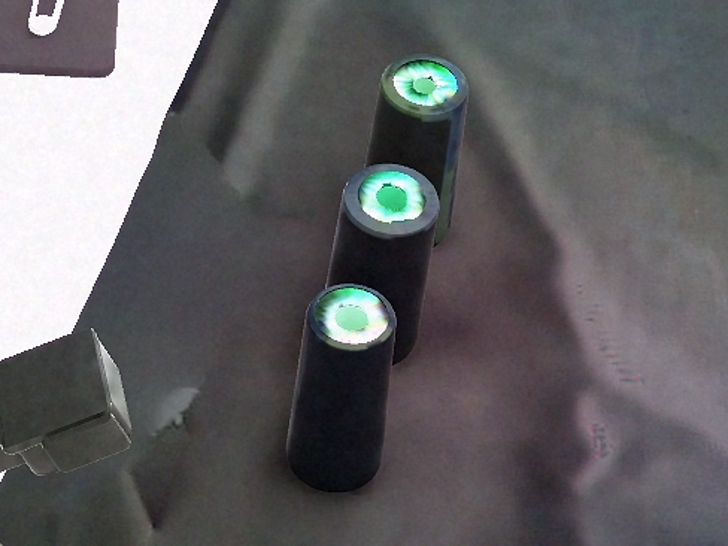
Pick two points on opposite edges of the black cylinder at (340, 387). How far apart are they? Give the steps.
True size ≈ 4.9 cm
Edges: (295, 383), (389, 393)
Apparent size = √((389 - 295)² + (393 - 383)²) = 95 px
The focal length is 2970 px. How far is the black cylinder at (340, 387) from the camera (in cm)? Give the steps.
Distance = focal length × true size / apparent size = 2970 × 4.9 / 95 = 153.2 cm
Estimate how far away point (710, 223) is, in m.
1.737
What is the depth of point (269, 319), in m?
1.655
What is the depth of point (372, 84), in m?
1.792
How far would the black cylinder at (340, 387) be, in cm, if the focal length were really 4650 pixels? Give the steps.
Distance = focal length × true size / apparent size = 4650 × 4.9 / 95 = 239.8 cm
